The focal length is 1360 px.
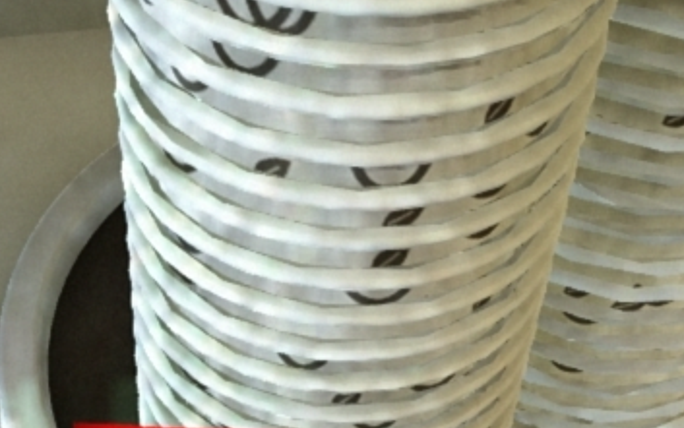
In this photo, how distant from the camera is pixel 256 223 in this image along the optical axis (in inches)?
9.07

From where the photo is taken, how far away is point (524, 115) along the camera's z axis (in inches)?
8.81

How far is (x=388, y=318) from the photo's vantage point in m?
0.243

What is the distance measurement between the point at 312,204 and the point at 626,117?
0.092 meters

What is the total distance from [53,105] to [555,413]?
0.762ft

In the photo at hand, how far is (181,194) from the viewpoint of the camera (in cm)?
23.6

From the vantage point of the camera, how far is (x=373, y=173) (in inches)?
8.79

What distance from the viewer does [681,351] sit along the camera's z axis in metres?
0.341

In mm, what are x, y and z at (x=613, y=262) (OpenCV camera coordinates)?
(61, 11, 312)

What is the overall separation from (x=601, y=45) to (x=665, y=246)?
86 millimetres

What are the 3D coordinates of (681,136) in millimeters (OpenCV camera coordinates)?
(69, -16, 285)

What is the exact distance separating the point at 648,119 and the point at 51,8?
29.9 centimetres

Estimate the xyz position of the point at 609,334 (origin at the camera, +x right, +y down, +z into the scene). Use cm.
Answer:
(6.5, 2.9, 33.3)

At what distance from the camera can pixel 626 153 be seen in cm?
29.4

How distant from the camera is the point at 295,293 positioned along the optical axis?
0.801 ft

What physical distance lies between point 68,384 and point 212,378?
12.0 cm

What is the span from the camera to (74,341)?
1.265 feet
